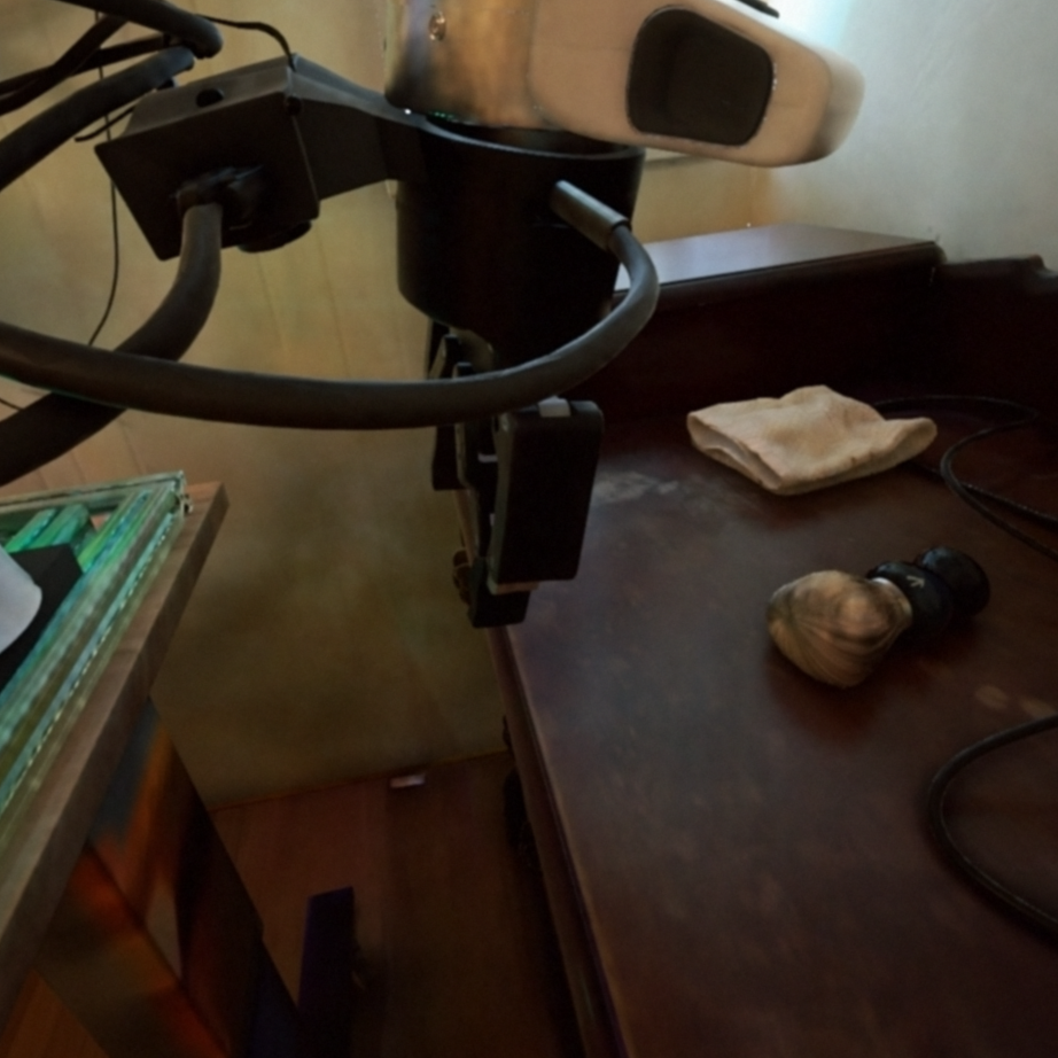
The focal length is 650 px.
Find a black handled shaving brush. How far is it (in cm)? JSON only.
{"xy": [944, 583], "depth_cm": 31.9}
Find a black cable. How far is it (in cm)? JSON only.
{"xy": [959, 862], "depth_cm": 22.6}
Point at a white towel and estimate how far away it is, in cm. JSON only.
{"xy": [744, 433], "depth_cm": 48.1}
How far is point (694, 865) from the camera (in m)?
0.240
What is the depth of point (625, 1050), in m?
0.194
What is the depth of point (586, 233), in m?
0.153
